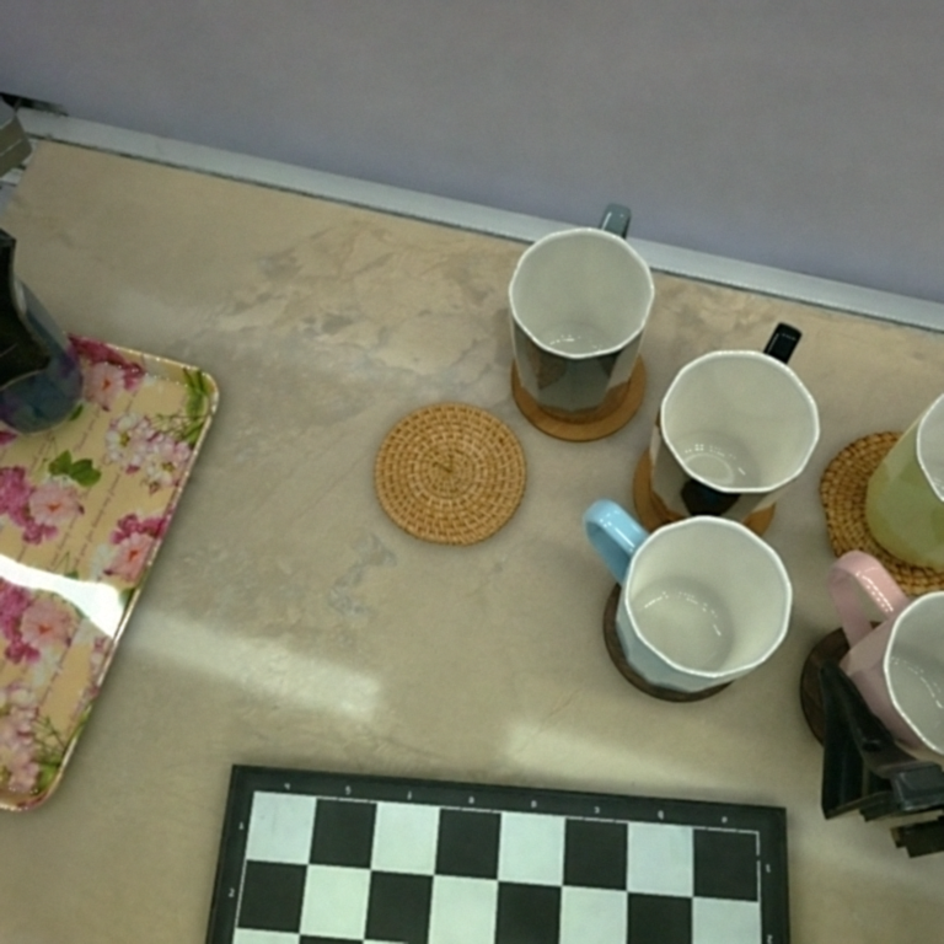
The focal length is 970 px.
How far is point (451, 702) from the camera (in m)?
0.592
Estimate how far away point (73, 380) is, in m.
0.635
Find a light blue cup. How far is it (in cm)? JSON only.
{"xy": [698, 577], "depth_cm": 57.9}
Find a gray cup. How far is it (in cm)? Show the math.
Pixel: (604, 310)
Edges: (566, 230), (602, 409)
Size in the image = sqrt((602 - 566)^2 + (409 - 230)^2) = 183 px
True size ≈ 11.5 cm
Distance = focal length * true size / size in the image = 970 * 11.5 / 183 = 61.0 cm
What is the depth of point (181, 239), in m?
0.715
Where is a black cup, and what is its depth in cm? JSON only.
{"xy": [715, 443], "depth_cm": 62.3}
